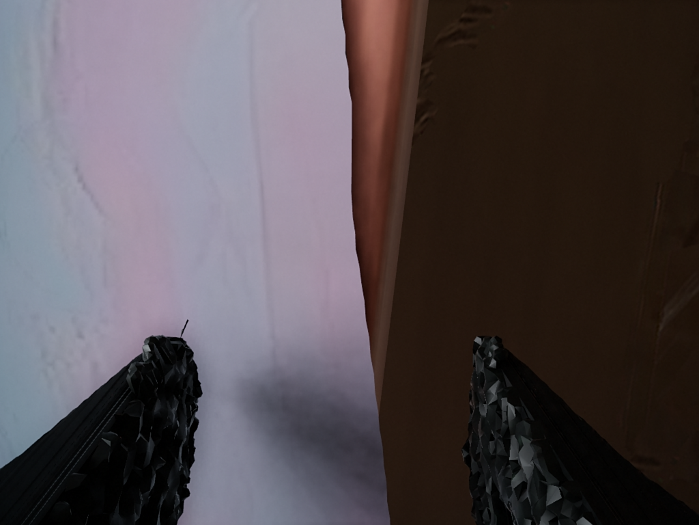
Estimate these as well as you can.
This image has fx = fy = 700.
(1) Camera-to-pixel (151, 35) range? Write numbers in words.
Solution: one hundred eleven millimetres
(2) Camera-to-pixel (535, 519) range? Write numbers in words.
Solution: sixty-eight millimetres
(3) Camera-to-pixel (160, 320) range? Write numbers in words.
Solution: one hundred thirteen millimetres
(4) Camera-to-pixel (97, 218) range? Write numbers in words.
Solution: one hundred fourteen millimetres
